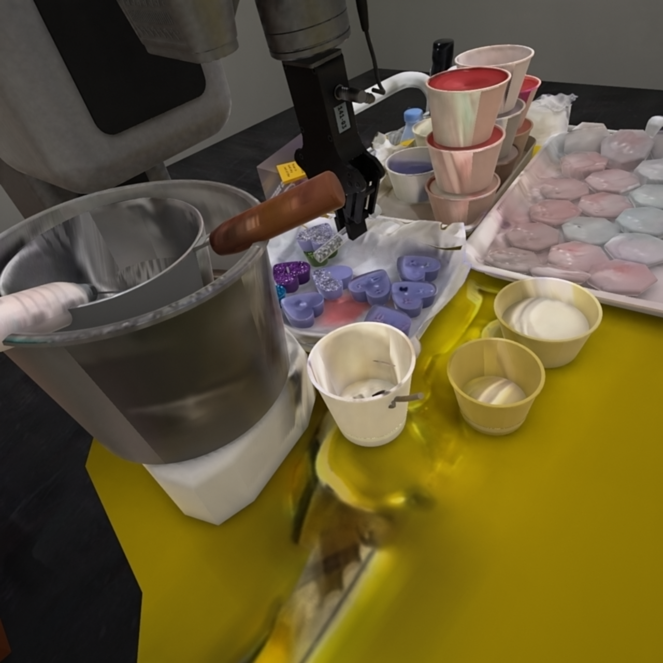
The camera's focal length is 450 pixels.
[INFO] the spot at (128, 245) depth: 297 mm
[INFO] the pale green octagonal disc at (591, 227) depth: 416 mm
[INFO] the white cup at (344, 369) depth: 310 mm
[INFO] the spot at (230, 480) depth: 257 mm
